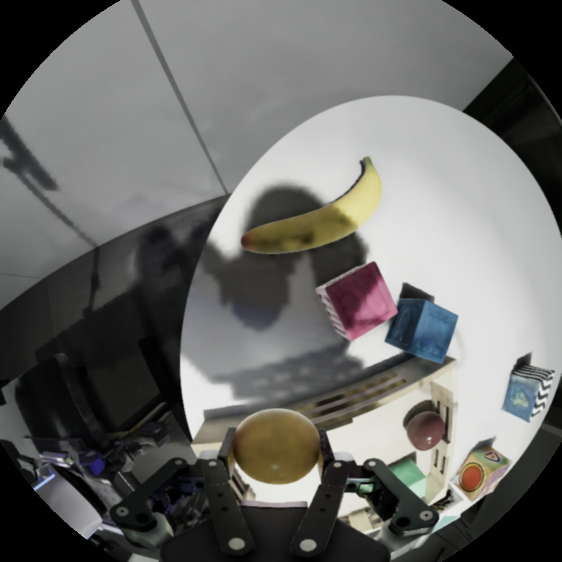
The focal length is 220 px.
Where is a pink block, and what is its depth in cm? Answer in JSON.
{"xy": [353, 306], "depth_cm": 18.2}
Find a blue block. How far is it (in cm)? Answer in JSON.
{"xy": [416, 321], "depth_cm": 18.5}
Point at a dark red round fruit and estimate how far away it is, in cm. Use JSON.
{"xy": [426, 435], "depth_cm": 17.5}
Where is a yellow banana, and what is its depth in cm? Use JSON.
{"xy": [283, 232], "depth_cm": 20.4}
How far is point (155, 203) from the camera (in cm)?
84.1
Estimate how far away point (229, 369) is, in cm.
23.0
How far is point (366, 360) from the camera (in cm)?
23.1
